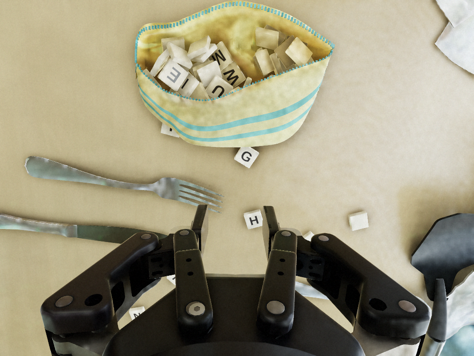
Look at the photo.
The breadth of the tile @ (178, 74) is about 1.9 centimetres.
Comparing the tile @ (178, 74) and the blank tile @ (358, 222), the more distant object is the blank tile.
